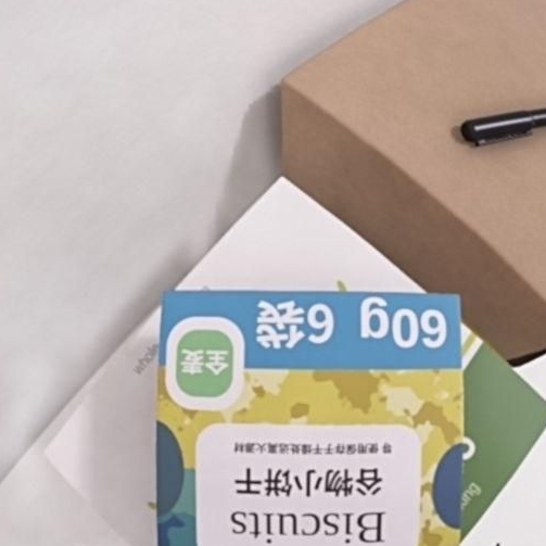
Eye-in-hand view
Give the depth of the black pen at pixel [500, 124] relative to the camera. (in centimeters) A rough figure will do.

18 centimetres.

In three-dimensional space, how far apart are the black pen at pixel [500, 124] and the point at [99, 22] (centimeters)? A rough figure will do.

17 centimetres.

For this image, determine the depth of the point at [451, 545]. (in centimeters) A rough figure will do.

9 centimetres.

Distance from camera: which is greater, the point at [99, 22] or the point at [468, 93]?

The point at [468, 93].

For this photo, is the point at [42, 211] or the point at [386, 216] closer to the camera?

The point at [42, 211].

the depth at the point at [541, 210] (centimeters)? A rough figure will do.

17 centimetres.

